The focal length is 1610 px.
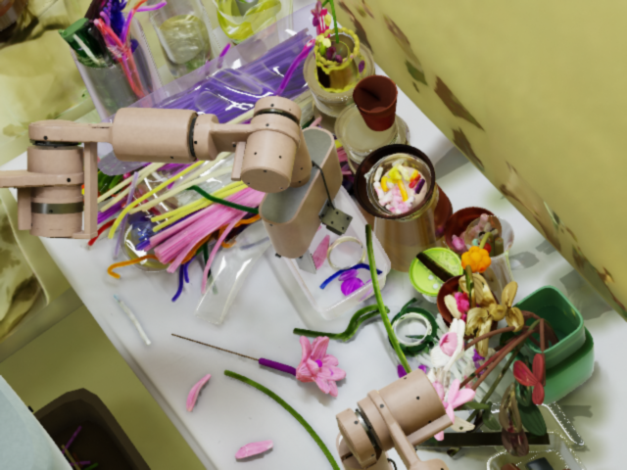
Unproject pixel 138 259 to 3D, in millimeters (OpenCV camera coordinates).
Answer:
(-244, 35, 2237)

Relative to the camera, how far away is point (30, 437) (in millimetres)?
1537

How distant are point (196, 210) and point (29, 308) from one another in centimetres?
61.1

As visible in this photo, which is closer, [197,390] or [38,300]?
[197,390]

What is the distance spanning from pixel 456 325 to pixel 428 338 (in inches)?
8.99

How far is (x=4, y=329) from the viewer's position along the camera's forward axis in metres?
2.720

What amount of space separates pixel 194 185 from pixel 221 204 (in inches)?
1.89

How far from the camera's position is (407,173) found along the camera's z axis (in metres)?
2.045

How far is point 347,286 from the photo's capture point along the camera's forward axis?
85.91 inches

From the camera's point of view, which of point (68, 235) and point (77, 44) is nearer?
point (68, 235)

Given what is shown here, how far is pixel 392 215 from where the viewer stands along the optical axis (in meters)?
2.042

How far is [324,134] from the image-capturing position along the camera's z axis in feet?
6.837

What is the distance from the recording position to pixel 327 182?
2098mm

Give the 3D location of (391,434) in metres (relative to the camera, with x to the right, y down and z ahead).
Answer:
(0.079, 0.203, 1.638)

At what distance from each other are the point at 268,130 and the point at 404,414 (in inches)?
16.57

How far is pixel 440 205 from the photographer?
212.5 centimetres

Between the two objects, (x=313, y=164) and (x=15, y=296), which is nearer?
(x=313, y=164)

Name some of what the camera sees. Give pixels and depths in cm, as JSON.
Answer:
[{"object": "bent green pipe cleaner", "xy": [344, 335], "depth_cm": 215.6}, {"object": "pink flower", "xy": [313, 352], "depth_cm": 212.0}, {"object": "empty clear bag", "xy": [220, 279], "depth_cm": 221.8}]
